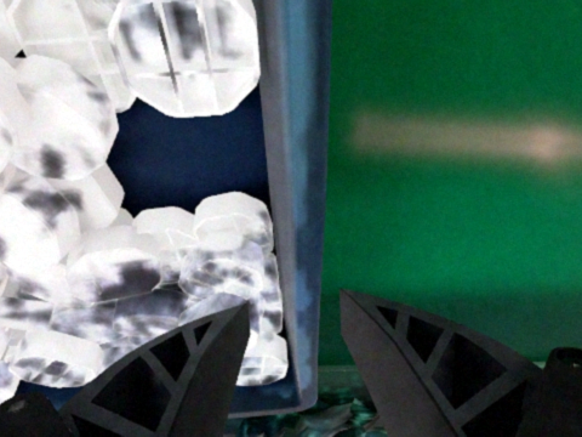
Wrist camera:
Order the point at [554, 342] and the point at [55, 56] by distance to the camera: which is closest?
The point at [55, 56].
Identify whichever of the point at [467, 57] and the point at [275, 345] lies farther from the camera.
The point at [275, 345].
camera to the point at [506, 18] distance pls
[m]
0.169 m.
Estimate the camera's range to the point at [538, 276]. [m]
0.309 m.
